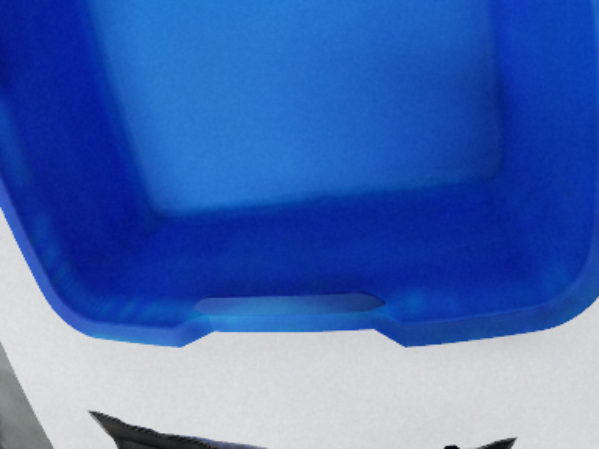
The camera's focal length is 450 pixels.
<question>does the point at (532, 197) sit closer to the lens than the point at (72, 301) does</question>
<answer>Yes</answer>
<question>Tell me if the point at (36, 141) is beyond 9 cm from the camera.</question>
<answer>Yes</answer>
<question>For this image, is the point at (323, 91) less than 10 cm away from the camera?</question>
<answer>No</answer>
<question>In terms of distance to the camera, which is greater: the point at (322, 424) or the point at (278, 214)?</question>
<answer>point at (322, 424)</answer>
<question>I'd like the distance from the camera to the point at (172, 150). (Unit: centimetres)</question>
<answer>22.5</answer>
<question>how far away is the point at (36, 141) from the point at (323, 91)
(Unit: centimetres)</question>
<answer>13.4</answer>
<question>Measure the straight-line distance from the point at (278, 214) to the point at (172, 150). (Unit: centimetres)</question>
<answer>6.6</answer>
